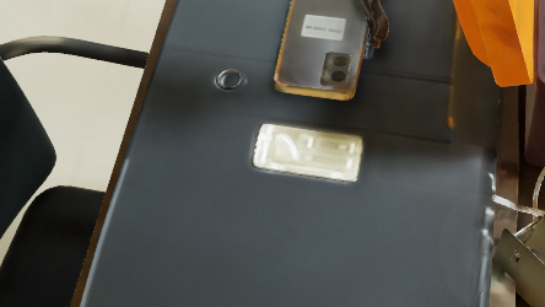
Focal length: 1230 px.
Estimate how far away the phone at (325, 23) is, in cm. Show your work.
Actual size ≈ 10.2 cm
Edge pixels: (288, 15), (385, 38)
Size in pixels = sqrt((385 - 288)^2 + (38 - 15)^2) = 100 px
Distance = focal length * actual size / size in pixels = 1230 * 10.2 / 100 = 125.5 cm
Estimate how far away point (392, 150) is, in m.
1.134
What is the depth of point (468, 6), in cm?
102.6
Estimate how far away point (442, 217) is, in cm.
109.0
